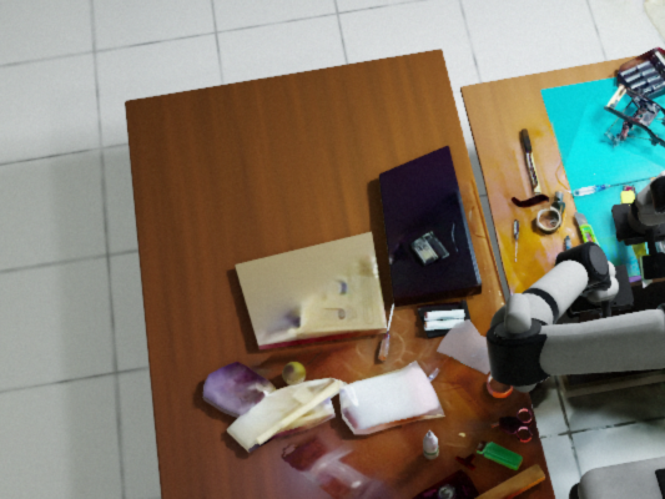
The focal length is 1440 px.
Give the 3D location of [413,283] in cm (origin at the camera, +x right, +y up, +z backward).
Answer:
(14.6, -6.2, -259.3)

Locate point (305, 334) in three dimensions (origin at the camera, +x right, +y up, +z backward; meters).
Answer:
(-0.049, -0.152, -2.566)

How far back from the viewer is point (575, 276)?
6.893 ft

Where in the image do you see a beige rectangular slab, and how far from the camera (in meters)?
(351, 298), 2.600 meters

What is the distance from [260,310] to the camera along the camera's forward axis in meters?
2.602

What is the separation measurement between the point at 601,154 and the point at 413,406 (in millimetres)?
641

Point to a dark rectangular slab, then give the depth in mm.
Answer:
(403, 187), 2709 mm

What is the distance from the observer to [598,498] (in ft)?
8.562

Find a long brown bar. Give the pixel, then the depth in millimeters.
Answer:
[502,489], 2368 millimeters

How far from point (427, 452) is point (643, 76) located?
89.3 cm

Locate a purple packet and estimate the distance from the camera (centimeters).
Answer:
(233,383), 251.9 centimeters

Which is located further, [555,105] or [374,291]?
[555,105]

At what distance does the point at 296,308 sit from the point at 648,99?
2.529 ft

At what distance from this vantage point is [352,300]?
8.525 feet

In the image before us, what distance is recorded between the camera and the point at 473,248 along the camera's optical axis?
262.4 cm

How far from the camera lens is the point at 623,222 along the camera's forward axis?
248.0 centimetres

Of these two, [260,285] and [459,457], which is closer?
[459,457]

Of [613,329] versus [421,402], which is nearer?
[613,329]

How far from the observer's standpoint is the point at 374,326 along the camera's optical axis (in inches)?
100.97

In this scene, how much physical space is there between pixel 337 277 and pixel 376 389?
0.245m

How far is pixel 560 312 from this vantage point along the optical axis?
6.732ft
